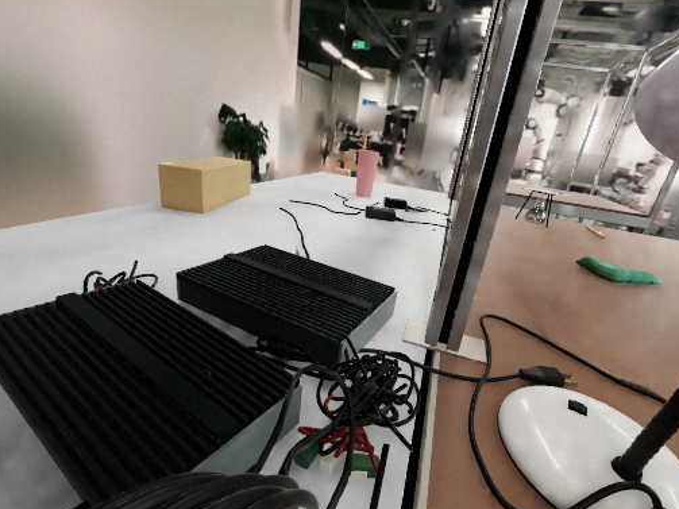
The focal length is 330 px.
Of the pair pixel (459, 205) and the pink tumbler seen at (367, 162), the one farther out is the pink tumbler seen at (367, 162).
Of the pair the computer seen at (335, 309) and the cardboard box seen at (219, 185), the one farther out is the cardboard box.
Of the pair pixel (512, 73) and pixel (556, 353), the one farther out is pixel (556, 353).
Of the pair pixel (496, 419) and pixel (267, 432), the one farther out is pixel (496, 419).
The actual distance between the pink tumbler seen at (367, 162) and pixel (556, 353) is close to 93.6 centimetres.
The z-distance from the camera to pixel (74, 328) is 28.4 centimetres.
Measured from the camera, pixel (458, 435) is 26.3 centimetres away.
